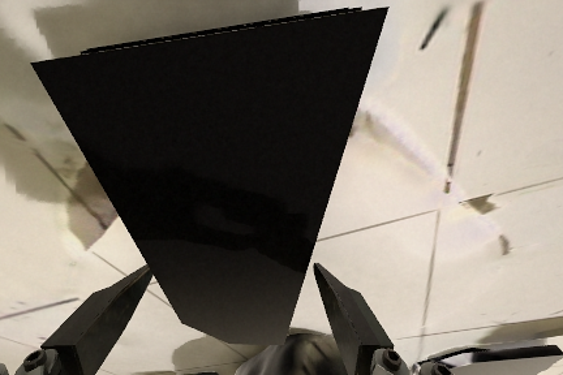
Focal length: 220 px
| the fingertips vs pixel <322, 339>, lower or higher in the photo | higher |
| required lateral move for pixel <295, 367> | right |
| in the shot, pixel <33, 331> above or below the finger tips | below |
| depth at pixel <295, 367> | 27.8cm |
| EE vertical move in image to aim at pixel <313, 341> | down |
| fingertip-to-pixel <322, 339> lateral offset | right 11.6cm |
